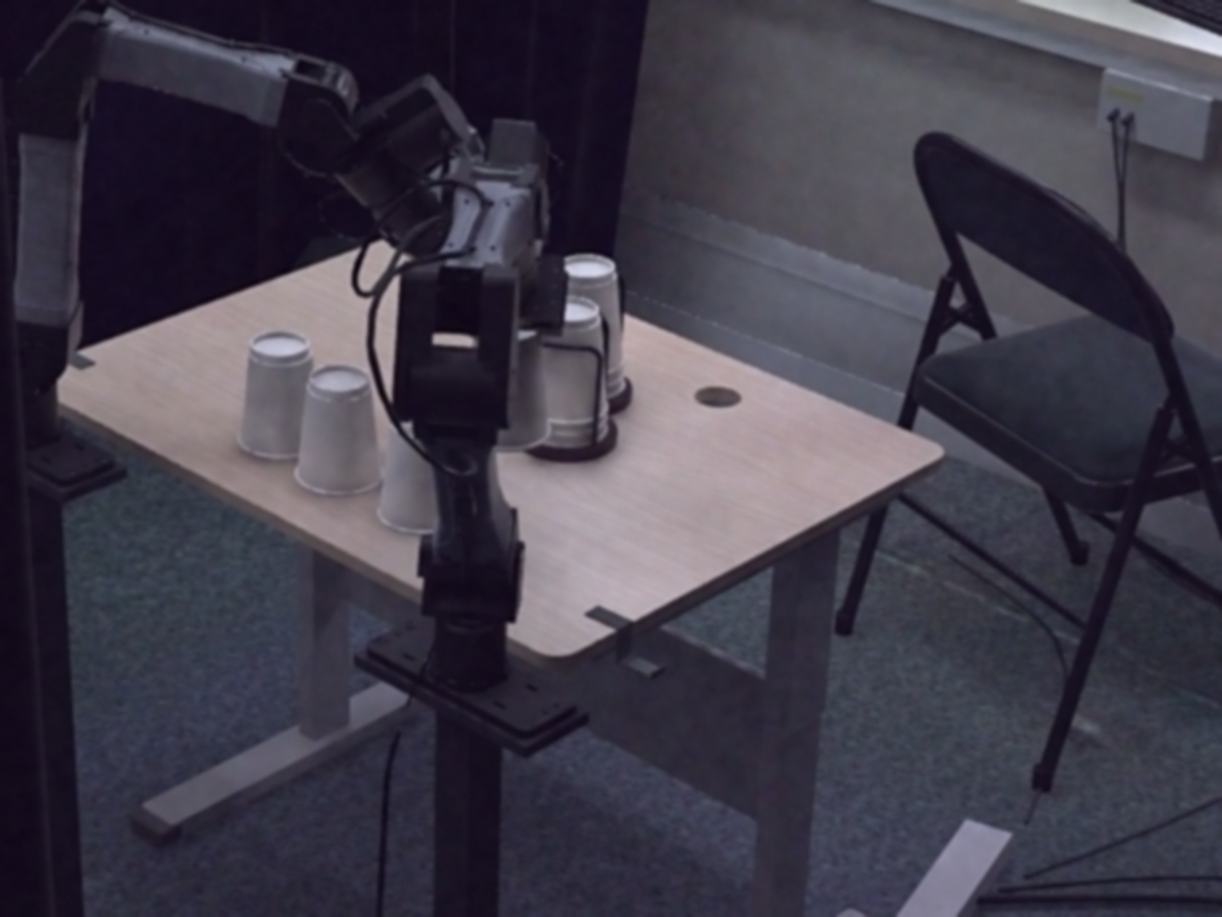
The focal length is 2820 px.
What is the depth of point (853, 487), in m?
2.842
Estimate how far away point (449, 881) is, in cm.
253.3
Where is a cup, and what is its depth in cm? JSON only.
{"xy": [336, 459], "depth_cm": 276.9}
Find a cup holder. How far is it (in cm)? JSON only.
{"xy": [579, 452], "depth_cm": 285.9}
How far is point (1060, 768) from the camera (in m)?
3.561
